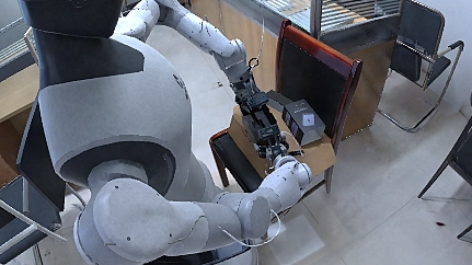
the dark printed retail box at [301, 130] estimated length: 7.4in
camera range to the wooden chair at [313, 59]: 39.9in
the dark printed retail box at [301, 130] width (real): 5.0in
the dark printed retail box at [301, 130] depth estimate: 39.6in
